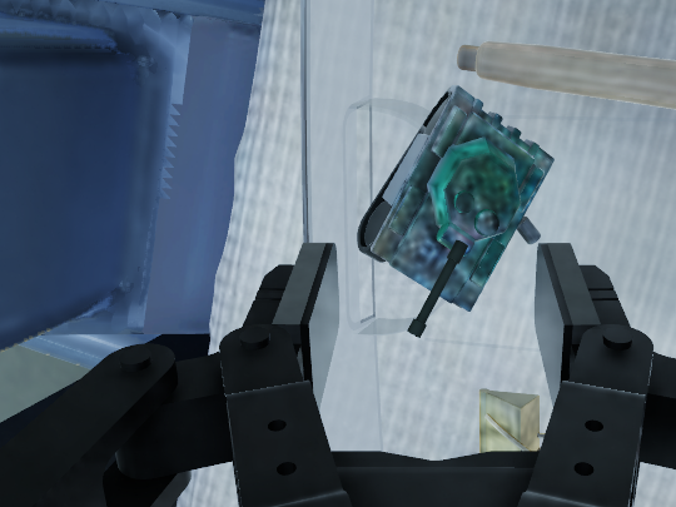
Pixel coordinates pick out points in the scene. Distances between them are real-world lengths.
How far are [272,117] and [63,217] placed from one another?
0.692 ft

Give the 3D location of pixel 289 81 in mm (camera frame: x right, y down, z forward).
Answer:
(-23, -84, 411)

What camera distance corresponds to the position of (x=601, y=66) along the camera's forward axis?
0.708 ft

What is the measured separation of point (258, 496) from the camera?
10.5cm

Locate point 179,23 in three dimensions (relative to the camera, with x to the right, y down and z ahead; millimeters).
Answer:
(-112, -164, 605)

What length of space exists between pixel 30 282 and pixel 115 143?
0.356 feet

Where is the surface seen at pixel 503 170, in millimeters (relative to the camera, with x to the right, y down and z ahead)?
(43, -21, 212)

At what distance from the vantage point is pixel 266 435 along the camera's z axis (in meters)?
0.116

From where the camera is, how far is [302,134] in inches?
8.37

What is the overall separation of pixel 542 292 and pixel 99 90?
0.451m

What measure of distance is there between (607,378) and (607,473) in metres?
0.029

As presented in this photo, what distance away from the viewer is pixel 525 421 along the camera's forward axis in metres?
0.251

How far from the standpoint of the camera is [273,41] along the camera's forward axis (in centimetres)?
40.9

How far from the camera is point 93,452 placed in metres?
0.125

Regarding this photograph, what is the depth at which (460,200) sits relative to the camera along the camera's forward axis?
21.1 centimetres

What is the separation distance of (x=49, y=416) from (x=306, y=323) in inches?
1.72

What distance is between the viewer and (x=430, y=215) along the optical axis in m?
0.217
